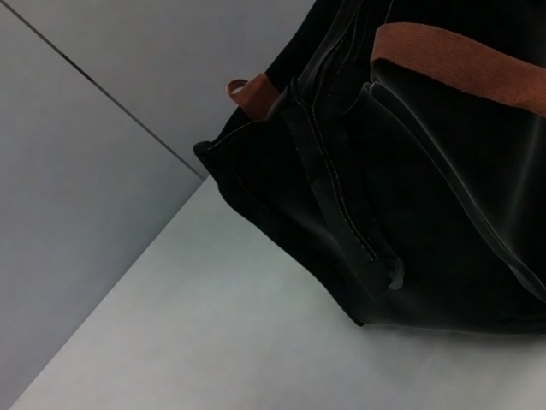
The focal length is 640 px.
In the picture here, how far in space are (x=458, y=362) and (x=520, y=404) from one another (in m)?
0.045

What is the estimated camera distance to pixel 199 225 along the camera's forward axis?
686mm

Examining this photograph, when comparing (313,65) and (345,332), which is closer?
(313,65)

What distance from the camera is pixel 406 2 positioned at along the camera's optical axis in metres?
0.335

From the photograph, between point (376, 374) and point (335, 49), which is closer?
point (335, 49)

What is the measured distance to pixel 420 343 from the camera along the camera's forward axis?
0.414 metres

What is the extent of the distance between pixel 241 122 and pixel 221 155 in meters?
0.024

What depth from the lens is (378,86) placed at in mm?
274

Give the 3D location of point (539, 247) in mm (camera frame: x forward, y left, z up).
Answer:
(356, -144, -23)

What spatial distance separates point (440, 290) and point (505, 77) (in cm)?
11.8

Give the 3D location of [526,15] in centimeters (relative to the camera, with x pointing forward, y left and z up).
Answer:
(36.3, -14.3, 10.7)

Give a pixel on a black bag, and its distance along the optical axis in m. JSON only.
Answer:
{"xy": [427, 208], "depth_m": 0.324}

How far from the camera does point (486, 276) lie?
13.58 inches

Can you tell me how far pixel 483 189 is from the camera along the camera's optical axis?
1.028 ft

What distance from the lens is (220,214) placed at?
67.2cm

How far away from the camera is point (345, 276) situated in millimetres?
425

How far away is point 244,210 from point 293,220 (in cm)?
3.2

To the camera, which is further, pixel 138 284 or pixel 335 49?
pixel 138 284
